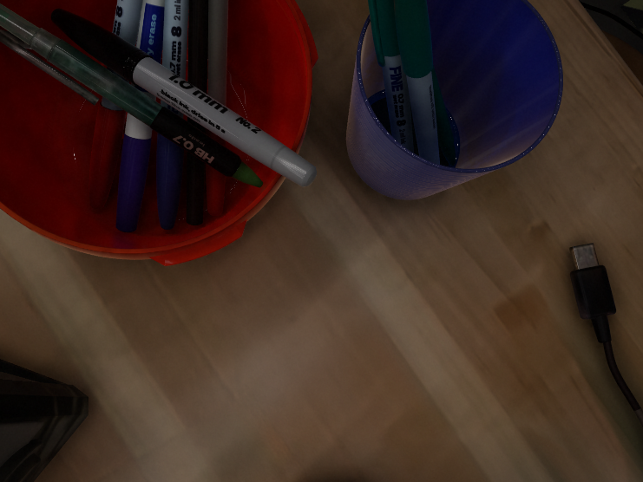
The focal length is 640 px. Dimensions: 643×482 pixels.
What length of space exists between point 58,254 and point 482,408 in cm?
22.2

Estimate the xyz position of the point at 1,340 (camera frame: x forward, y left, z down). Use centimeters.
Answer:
(30.2, 15.0, 4.7)

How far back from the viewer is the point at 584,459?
32.4 centimetres

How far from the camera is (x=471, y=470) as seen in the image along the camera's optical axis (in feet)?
1.039

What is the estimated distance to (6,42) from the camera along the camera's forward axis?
25.6 cm

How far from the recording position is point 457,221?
0.336 m

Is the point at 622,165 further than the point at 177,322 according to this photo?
Yes

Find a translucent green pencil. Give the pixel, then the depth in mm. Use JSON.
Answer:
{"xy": [149, 110], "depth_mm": 270}

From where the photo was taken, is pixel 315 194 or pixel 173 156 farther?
pixel 315 194

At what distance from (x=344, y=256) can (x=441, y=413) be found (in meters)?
0.092

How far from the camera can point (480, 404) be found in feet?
1.057

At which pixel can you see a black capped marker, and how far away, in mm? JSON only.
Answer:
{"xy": [221, 117], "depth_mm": 242}

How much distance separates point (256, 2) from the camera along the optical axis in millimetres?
279

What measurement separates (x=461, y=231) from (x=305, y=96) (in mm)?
120

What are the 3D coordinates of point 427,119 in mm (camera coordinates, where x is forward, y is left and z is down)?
(275, -45, -52)

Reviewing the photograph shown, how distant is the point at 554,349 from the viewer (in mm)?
331

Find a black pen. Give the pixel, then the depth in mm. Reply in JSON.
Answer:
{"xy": [200, 9], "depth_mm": 263}

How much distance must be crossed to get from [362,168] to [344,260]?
48 millimetres

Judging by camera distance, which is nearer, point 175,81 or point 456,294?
point 175,81

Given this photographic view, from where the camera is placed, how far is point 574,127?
35.1 centimetres
